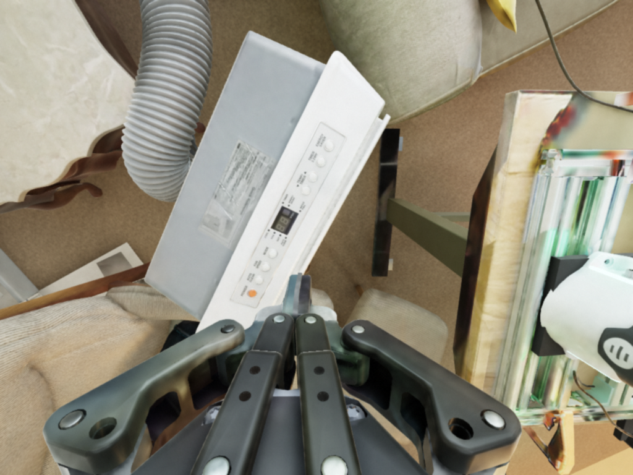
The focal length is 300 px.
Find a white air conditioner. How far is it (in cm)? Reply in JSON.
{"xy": [325, 128], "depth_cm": 42.8}
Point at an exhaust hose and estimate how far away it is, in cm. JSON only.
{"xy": [152, 112], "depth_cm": 56.0}
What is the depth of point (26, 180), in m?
0.651
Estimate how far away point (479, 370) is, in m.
0.561
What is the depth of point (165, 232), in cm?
49.7
